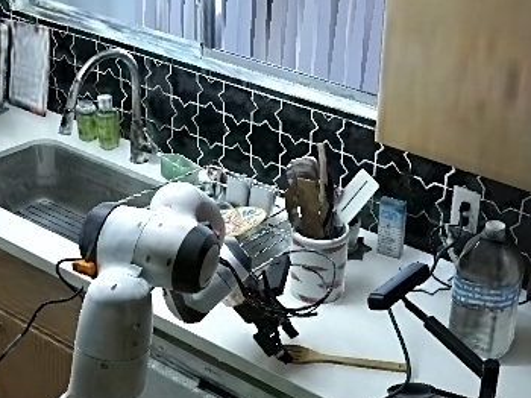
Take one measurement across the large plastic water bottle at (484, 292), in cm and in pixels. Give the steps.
Physical size: about 14.8 cm
Endpoints: (452, 288), (518, 298)
Size in the image = sqrt((518 - 452)^2 + (298 - 288)^2) = 67 px
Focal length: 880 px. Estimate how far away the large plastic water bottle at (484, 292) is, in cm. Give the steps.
Depth = focal length * physical size / size in the image = 880 * 14.8 / 67 = 194.4 cm
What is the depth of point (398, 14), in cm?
183.4
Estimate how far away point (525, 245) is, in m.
2.202
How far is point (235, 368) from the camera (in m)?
1.972
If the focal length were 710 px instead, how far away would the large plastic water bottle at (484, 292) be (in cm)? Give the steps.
Depth = focal length * physical size / size in the image = 710 * 14.8 / 67 = 156.8 cm
